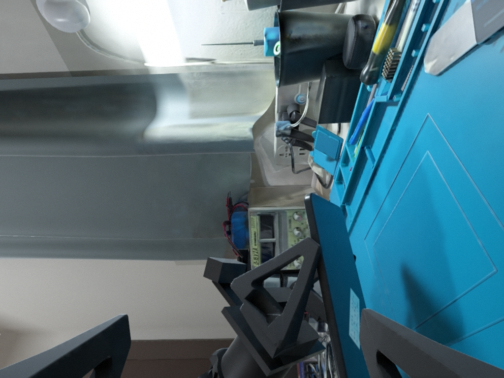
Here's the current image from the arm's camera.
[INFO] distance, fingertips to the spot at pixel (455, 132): 19.3 centimetres
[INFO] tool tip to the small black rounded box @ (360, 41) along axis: 27.4 centimetres
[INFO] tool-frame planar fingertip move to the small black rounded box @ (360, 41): 12.9 centimetres right and 16.2 centimetres up
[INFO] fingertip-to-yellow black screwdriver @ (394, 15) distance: 28.6 centimetres
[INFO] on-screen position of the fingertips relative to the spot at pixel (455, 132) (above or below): Below
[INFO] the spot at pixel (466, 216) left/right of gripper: Right
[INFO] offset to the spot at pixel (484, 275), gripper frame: 14.6 centimetres right, 1.7 centimetres down and 6.5 centimetres forward
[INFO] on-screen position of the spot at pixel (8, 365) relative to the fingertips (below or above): Below
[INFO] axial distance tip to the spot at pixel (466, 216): 8.7 centimetres
